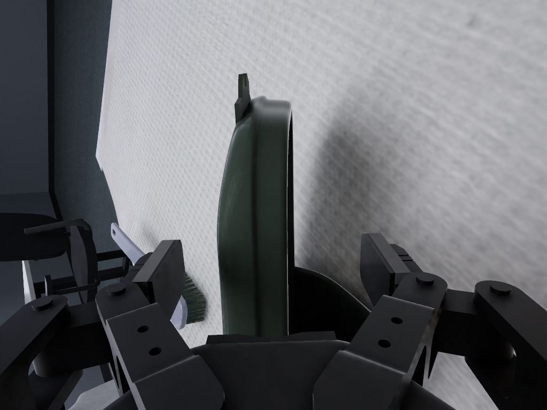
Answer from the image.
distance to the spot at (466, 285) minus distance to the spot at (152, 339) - 10 cm
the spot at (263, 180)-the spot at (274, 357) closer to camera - the spot at (274, 357)
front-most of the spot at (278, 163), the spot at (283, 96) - the spot at (278, 163)
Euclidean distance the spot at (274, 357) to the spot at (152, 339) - 3 cm
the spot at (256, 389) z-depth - 7 cm
